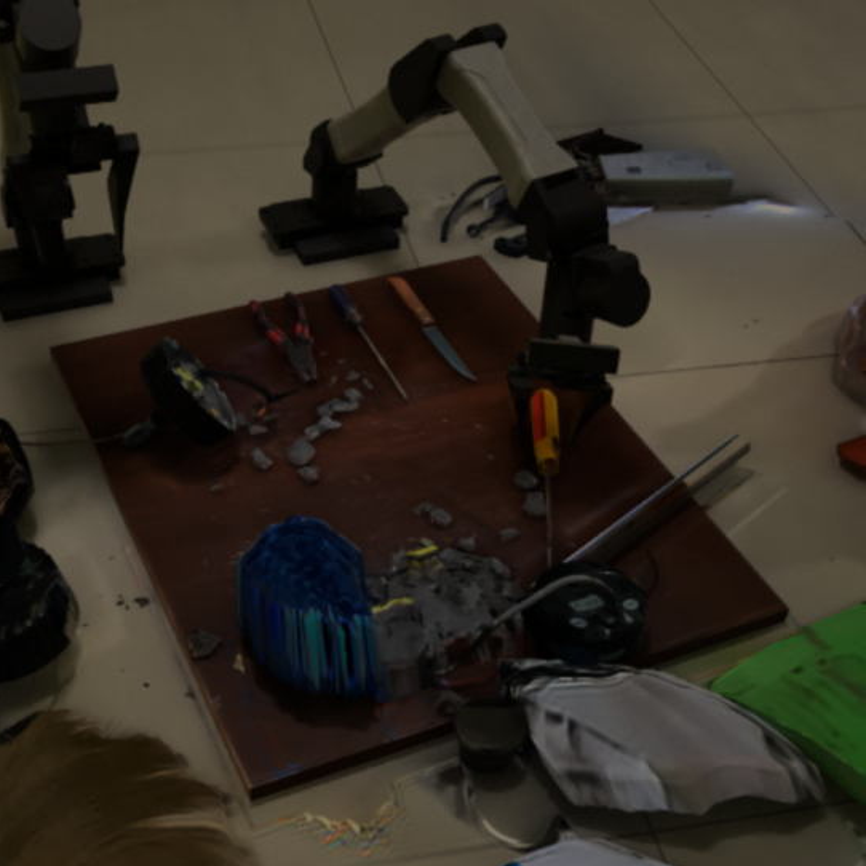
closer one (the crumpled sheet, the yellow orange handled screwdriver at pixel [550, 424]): The crumpled sheet
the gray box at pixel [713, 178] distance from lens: 1.9m
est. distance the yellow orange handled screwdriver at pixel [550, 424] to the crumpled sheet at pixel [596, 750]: 0.5m
